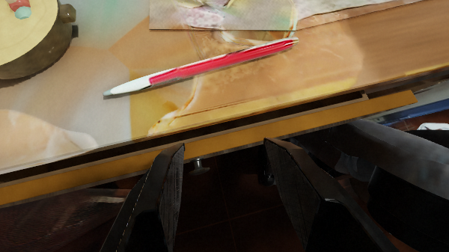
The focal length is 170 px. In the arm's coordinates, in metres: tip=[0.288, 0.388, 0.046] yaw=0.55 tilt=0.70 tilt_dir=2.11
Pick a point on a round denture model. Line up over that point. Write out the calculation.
Round denture model: at (7, 42)
Going straight down, the gripper lands at: (222, 144)
Error right in the picture ≈ -0.151 m
Error up in the picture ≈ 0.074 m
Picture right, in the arm's axes = (cos(yaw), sin(yaw)) = (cos(0.55), sin(0.55)) = (0.853, 0.523)
Picture up, in the arm's axes = (-sin(yaw), cos(yaw)) = (-0.523, 0.853)
Move = error right * picture right + error up * picture up = -0.151 * (0.853, 0.523) + 0.074 * (-0.523, 0.853) = (-0.168, -0.016) m
Goal = tip + move = (0.288, 0.388) + (-0.168, -0.016) = (0.120, 0.372) m
Length of the move = sqrt((-0.168)^2 + (-0.016)^2) = 0.169 m
Lined up before the move (within 0.02 m)? 0.169 >= 0.02, so no
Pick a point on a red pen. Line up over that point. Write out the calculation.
Red pen: at (197, 66)
Going straight down, the gripper lands at: (222, 144)
Error right in the picture ≈ -0.018 m
Error up in the picture ≈ 0.057 m
Picture right, in the arm's axes = (cos(yaw), sin(yaw)) = (cos(0.55), sin(0.55)) = (0.853, 0.523)
Picture up, in the arm's axes = (-sin(yaw), cos(yaw)) = (-0.523, 0.853)
Move = error right * picture right + error up * picture up = -0.018 * (0.853, 0.523) + 0.057 * (-0.523, 0.853) = (-0.045, 0.039) m
Goal = tip + move = (0.288, 0.388) + (-0.045, 0.039) = (0.243, 0.427) m
Length of the move = sqrt((-0.045)^2 + 0.039^2) = 0.060 m
Lined up before the move (within 0.02 m)? 0.060 >= 0.02, so no
